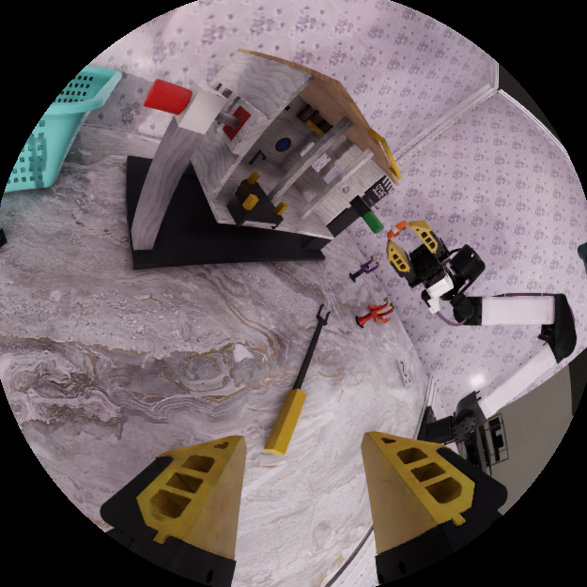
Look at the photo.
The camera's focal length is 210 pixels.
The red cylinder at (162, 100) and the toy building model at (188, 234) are 16 centimetres apart.
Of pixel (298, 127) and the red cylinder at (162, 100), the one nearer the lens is the red cylinder at (162, 100).
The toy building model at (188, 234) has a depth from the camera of 21 centimetres.
